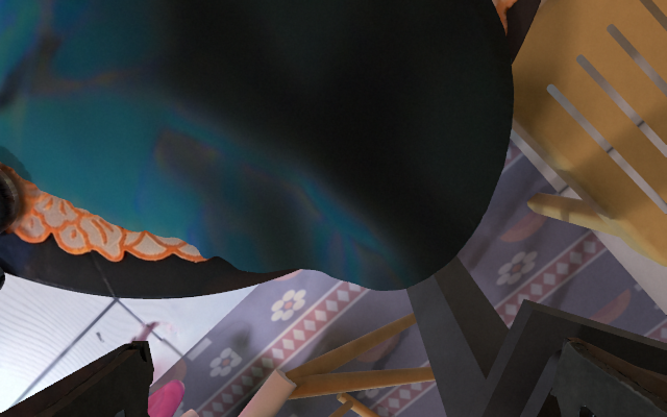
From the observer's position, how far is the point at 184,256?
23.6 centimetres

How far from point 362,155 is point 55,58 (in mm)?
152

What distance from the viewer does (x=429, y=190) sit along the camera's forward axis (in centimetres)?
21.7

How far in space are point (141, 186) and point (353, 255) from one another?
11.5cm

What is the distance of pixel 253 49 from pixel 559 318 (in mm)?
204

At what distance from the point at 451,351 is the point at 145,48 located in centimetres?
31.6

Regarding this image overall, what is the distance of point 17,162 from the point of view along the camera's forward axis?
0.22 metres

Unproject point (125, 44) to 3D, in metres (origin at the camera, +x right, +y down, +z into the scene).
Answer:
(-0.097, -0.077, 0.202)

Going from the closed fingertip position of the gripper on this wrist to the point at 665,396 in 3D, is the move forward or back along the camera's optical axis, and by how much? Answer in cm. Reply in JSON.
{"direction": "back", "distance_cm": 3.0}

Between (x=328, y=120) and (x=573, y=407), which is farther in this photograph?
(x=328, y=120)

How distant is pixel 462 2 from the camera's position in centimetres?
19.6

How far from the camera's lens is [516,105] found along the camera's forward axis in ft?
1.45

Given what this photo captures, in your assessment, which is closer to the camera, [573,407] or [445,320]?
[573,407]

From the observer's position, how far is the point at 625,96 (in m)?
0.44

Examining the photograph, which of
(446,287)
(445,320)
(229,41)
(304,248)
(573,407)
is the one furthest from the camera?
(446,287)

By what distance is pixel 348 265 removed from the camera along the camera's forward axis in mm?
230

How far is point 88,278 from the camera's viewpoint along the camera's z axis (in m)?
0.24

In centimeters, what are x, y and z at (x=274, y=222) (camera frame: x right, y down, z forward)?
(-3.0, 0.7, 22.4)

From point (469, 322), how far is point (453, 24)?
0.27 meters

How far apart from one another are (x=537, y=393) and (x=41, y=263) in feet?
0.89

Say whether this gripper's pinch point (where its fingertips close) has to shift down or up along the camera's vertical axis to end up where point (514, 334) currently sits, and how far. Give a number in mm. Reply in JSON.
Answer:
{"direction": "down", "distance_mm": 34}

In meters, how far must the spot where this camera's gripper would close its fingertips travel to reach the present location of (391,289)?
0.14

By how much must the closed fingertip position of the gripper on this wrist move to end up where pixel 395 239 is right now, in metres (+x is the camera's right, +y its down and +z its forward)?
(0.029, -0.019, 0.128)

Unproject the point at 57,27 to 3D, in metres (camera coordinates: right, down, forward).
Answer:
(-0.128, -0.084, 0.201)

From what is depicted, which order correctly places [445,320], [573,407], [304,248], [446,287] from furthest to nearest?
[446,287]
[445,320]
[304,248]
[573,407]

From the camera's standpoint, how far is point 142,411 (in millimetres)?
94

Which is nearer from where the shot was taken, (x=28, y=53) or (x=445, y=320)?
(x=28, y=53)
